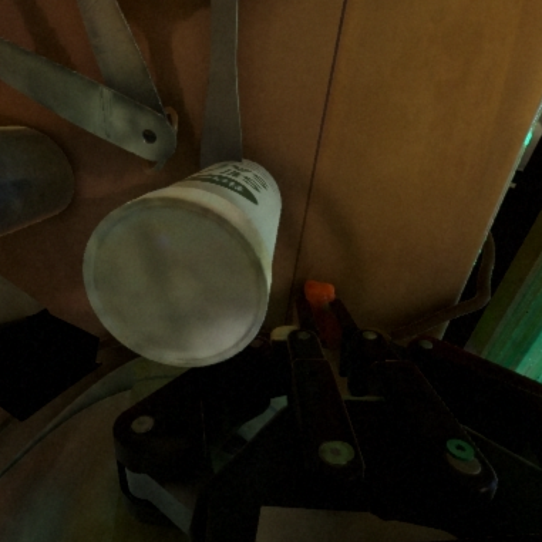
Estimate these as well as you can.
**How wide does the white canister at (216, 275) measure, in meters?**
0.049 meters

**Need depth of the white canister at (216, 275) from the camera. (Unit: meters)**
0.071 meters

